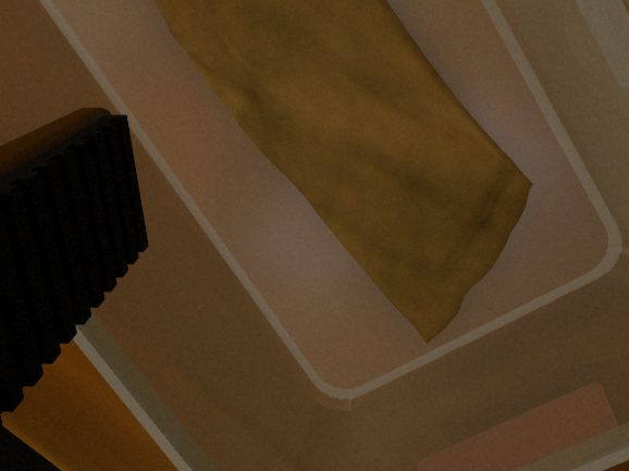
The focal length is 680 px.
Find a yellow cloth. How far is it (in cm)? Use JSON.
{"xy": [354, 73], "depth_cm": 14.3}
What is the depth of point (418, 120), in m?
0.14
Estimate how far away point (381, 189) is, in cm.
15.1
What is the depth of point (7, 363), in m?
0.07
